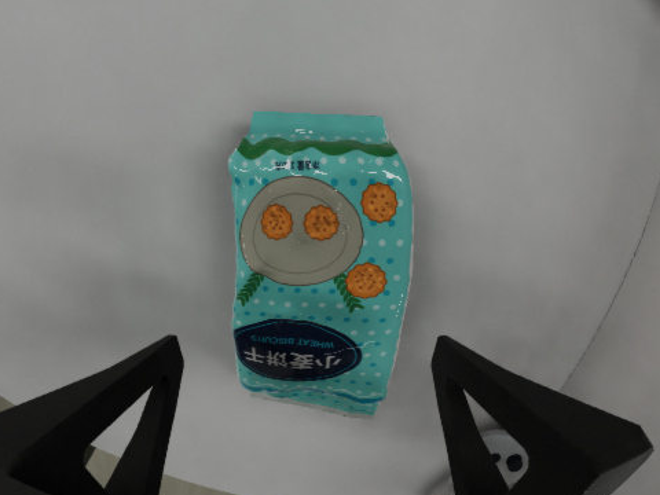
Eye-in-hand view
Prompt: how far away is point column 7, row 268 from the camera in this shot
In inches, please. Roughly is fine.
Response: About 7 in.

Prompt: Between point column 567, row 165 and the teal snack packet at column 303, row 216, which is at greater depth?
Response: Point column 567, row 165 sits farther back.

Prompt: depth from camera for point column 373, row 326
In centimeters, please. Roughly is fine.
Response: It's about 15 cm away.

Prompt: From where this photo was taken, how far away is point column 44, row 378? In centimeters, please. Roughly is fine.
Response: Around 22 cm.

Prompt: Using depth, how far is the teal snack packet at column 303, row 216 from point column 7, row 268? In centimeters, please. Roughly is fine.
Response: Straight line: 25 cm.

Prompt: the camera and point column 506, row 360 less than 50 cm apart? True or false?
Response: True.

